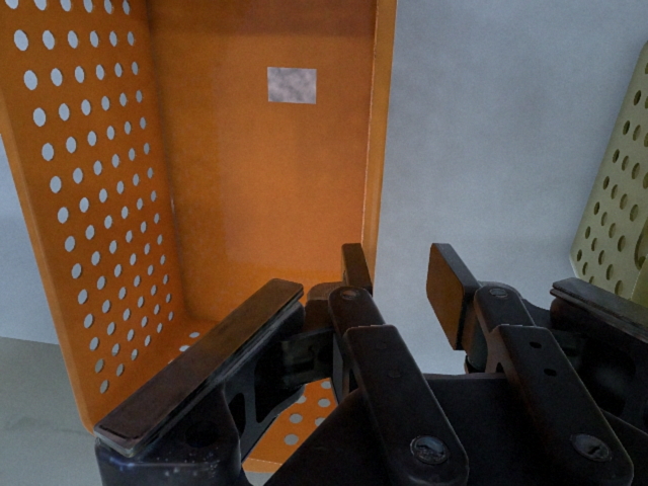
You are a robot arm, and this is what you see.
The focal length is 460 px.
[INFO] point (62, 68) offset from the fingertips along pointing direction (cm): 8.5
[INFO] TCP centering move for point (35, 21) (cm; count right and up as positive): (-15.1, 8.6)
[INFO] TCP correction for point (181, 32) (cm; use signs: + is right and up): (-10.7, 8.5)
